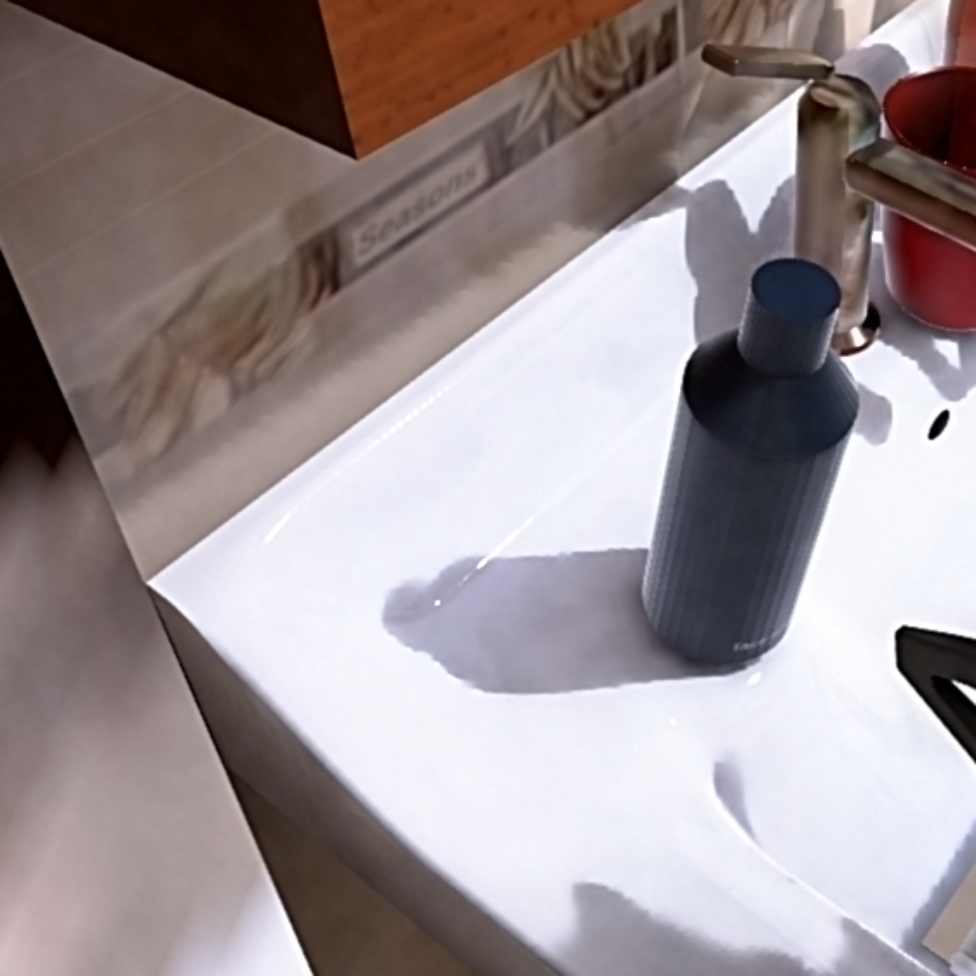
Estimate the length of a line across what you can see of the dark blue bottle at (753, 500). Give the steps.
Real size ≈ 5.7 cm
Edge pixels: (662, 477), (824, 518)
Apparent size = √((824 - 662)² + (518 - 477)²) = 167 px
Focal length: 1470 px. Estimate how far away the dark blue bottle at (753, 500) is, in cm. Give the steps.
Depth = focal length × real size / apparent size = 1470 × 5.7 / 167 = 50.2 cm
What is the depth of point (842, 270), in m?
0.642
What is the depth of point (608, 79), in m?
0.586
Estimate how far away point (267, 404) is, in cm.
50.4
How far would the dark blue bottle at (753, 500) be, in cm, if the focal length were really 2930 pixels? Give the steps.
Depth = focal length × real size / apparent size = 2930 × 5.7 / 167 = 100.0 cm
